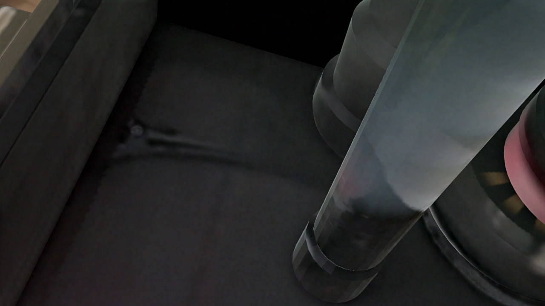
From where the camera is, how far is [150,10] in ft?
0.732

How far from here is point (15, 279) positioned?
6.03 inches

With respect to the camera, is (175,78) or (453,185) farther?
(175,78)

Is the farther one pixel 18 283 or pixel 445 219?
pixel 445 219

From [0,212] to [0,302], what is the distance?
0.031 metres

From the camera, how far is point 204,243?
7.23 inches

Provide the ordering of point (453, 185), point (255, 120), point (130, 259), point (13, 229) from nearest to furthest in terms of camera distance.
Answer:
point (13, 229) → point (130, 259) → point (453, 185) → point (255, 120)

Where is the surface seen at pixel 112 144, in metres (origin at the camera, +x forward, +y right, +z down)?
(0.198, -0.055, -0.003)

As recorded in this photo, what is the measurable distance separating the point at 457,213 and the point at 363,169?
0.244 feet

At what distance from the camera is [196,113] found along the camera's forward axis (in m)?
0.215

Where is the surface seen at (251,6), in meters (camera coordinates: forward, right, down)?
(0.227, -0.008, -0.058)

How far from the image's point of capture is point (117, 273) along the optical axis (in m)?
0.172

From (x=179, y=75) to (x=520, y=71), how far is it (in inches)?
5.70

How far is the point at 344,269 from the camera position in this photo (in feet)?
0.546

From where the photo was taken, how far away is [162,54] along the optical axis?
0.229 metres

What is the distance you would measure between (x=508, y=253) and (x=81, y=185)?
140 mm

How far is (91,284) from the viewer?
168 mm

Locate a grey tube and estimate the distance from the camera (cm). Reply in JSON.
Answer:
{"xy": [400, 156], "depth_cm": 12.8}
